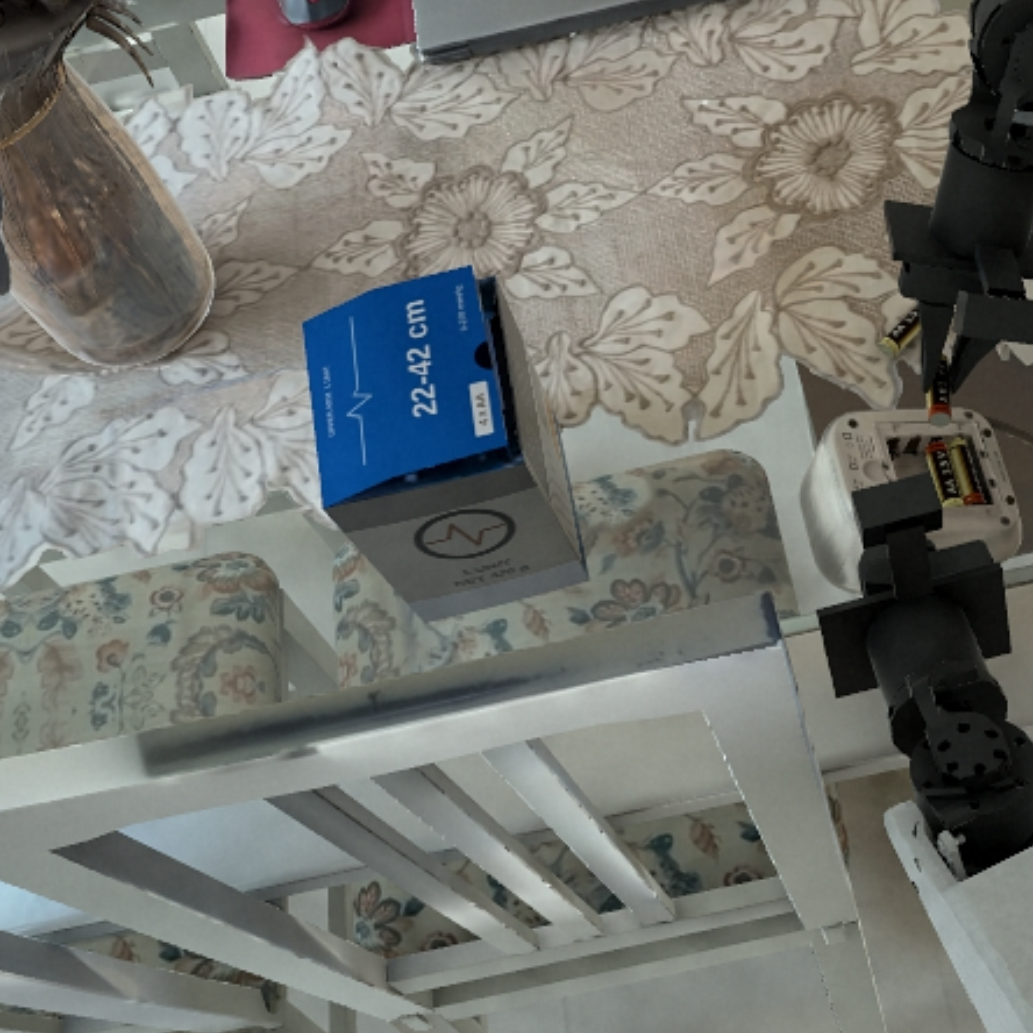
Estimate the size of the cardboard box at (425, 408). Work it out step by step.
Real size ≈ 22.0 cm
Endpoints: (395, 284), (475, 611)
Size in the image = sqrt((475 - 395)^2 + (611 - 284)^2) = 337 px
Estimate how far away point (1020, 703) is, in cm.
94.0
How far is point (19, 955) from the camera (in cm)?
89.7
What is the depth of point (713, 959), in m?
1.257
